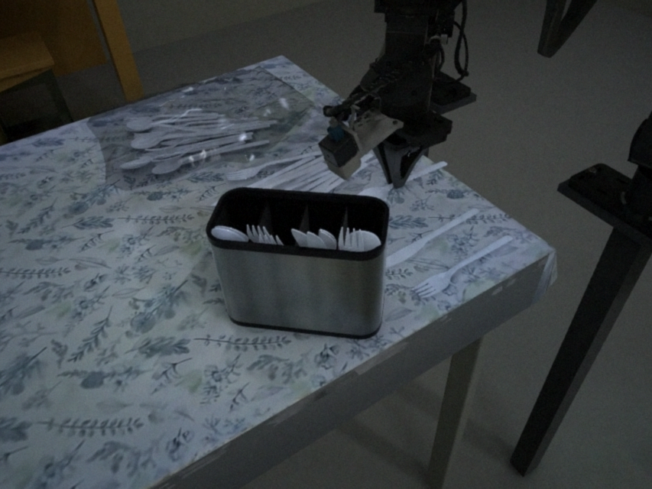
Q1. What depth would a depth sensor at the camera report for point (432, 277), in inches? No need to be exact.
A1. 25 inches

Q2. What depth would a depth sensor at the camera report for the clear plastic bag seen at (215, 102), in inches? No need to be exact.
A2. 36 inches

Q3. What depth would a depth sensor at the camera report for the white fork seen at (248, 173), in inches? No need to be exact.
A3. 32 inches

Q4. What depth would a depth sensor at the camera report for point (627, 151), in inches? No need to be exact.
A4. 81 inches

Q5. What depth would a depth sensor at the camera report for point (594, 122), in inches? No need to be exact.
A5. 87 inches

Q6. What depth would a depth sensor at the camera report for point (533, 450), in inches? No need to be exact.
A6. 44 inches

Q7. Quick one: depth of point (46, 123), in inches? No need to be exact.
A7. 87 inches

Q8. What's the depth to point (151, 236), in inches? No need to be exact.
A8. 28 inches

